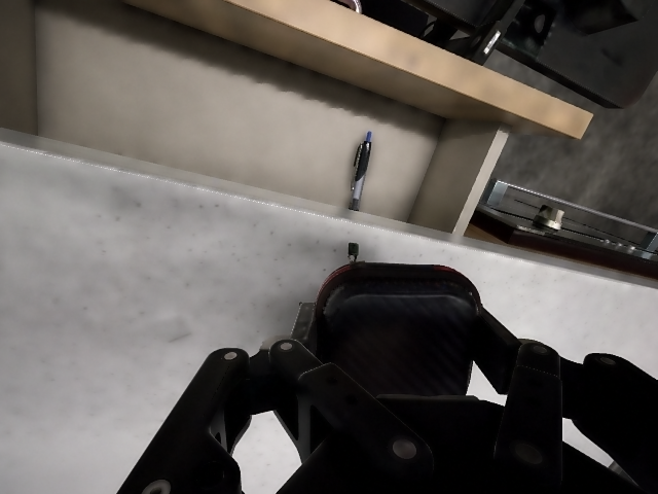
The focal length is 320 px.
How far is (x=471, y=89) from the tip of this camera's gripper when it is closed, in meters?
0.158

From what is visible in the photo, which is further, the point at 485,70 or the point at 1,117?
the point at 1,117

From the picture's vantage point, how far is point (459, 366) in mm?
138

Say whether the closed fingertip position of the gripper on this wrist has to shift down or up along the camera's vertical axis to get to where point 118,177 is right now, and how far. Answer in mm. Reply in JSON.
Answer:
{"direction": "up", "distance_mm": 69}

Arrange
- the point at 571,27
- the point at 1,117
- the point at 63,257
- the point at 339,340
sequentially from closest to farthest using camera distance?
the point at 339,340
the point at 63,257
the point at 1,117
the point at 571,27

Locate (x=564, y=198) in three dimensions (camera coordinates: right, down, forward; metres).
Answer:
(0.951, -0.197, 1.286)

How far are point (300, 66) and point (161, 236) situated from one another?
0.691ft

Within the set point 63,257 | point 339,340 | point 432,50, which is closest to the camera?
point 339,340

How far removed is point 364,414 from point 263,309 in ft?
0.434

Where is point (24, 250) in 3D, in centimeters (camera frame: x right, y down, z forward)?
(-15.2, 0.2, 15.9)

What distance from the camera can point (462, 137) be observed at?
0.307m

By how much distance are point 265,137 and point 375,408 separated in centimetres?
28.3

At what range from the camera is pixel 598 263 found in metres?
0.437

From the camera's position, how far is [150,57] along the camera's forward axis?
26.7 centimetres

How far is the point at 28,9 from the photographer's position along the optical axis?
0.772 ft

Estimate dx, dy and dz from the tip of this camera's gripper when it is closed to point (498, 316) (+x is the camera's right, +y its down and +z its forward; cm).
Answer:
(9.8, 1.7, 7.4)

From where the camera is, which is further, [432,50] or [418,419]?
[432,50]

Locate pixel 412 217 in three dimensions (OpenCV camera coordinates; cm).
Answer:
(9.6, -3.4, 36.6)

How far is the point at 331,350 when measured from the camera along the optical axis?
13.4 centimetres

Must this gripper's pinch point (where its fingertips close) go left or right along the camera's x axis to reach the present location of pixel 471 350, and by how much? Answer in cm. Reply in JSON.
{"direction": "right", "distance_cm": 3.0}

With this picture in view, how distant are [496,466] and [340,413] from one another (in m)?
0.034

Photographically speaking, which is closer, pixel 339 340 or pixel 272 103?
pixel 339 340

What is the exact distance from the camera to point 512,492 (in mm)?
65

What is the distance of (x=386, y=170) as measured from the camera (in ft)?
1.138

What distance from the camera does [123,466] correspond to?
0.746ft

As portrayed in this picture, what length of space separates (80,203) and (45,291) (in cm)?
5.5
